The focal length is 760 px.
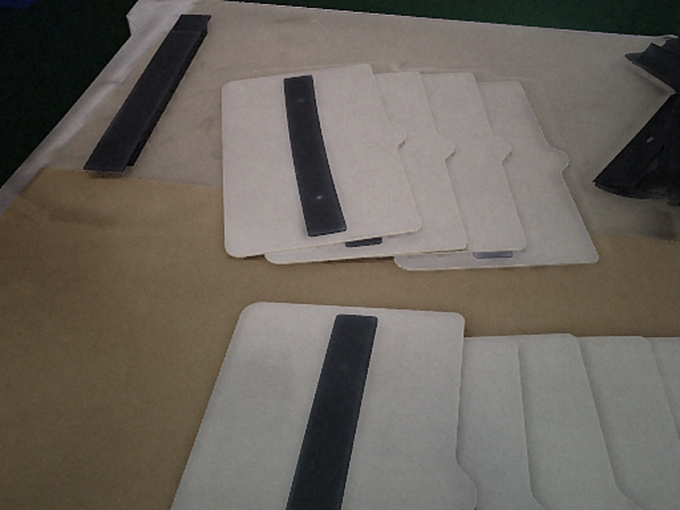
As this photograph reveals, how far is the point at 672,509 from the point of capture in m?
0.418

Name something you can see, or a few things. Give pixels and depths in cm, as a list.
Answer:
- white panel (545, 377): 49.0 cm
- thin panel (545, 223): 62.3 cm
- black strip (161, 68): 80.3 cm

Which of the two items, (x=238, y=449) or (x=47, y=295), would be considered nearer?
(x=238, y=449)

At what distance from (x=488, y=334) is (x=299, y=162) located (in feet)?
0.803

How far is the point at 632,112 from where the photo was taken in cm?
75.3

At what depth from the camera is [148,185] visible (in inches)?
26.51

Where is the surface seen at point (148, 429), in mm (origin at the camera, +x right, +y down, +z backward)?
(-122, 111, -481)

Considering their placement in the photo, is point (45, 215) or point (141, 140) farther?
point (141, 140)

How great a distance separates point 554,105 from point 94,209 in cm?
45.6

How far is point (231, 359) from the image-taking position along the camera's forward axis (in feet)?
1.699

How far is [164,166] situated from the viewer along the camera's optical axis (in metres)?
0.695

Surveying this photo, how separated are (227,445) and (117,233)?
0.783ft

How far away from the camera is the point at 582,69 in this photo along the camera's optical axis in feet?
2.683

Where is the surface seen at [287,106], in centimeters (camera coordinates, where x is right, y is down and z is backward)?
(-5.2, -14.8, -75.3)

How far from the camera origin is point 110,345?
53.4 cm

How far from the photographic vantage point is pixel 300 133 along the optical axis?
71.5 centimetres

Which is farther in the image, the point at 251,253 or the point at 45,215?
the point at 45,215

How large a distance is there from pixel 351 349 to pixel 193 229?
7.62 inches
